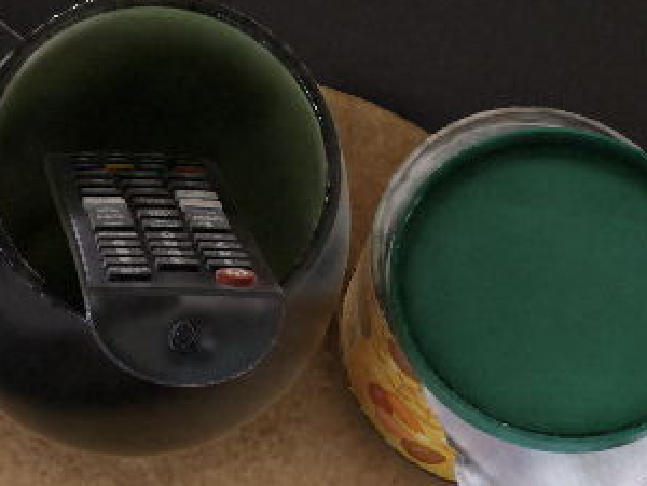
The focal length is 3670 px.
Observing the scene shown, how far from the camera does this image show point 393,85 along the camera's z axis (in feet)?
3.335

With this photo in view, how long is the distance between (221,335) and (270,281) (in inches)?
0.79

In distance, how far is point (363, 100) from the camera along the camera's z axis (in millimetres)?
1004

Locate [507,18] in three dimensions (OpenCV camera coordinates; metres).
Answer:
(0.052, -0.063, 1.028)

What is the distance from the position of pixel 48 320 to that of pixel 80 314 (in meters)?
0.010

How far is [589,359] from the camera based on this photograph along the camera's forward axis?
911 mm

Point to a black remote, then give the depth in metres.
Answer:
(195, 253), 0.830 metres

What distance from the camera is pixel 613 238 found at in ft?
3.043

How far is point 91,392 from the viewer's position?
2.888ft

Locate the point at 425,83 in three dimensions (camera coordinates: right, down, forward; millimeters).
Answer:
(28, -44, 1018)

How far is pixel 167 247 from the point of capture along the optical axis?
83.5cm

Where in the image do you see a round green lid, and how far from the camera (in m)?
[579,243], 0.926 m

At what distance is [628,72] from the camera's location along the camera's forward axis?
1.027 meters

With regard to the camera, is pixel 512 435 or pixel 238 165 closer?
pixel 512 435

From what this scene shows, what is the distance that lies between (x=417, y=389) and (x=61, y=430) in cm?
9.1

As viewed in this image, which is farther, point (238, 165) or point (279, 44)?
point (238, 165)

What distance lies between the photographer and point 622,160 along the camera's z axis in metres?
0.939

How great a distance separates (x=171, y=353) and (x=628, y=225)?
0.171 metres
